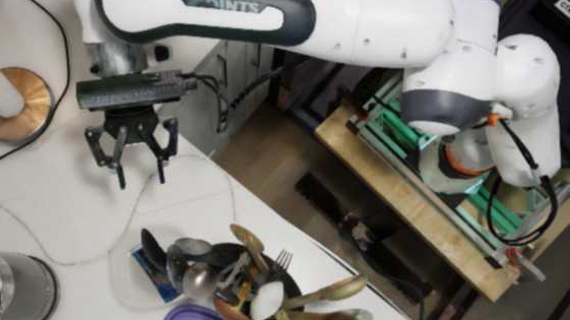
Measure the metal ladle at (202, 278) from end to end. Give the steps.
Actual span ≈ 6.1 cm
Endpoints: (183, 294), (214, 269)
Span in pixels = sqrt((214 - 183)^2 + (294 - 269)^2) = 40 px
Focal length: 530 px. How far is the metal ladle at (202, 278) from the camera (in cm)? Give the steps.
Depth = focal length * actual span / span in pixels = 530 * 6.1 / 40 = 80.8 cm
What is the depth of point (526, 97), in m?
0.711
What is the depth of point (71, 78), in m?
1.163
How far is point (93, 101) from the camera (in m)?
0.694
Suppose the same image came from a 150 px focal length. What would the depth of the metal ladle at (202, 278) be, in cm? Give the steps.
Depth = focal length * actual span / span in pixels = 150 * 6.1 / 40 = 22.9 cm
